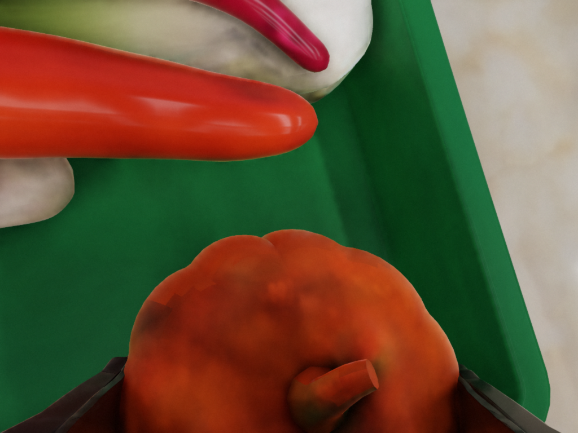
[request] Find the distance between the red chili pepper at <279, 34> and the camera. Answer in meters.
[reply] 0.180 meters
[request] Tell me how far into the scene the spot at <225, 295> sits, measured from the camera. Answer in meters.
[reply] 0.119 meters
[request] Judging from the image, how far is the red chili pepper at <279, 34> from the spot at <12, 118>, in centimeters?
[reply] 8.0 centimeters
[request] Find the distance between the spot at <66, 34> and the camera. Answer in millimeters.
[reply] 180 millimeters
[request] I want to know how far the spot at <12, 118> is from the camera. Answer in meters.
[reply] 0.143 meters
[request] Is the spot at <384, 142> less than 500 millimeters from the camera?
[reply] yes
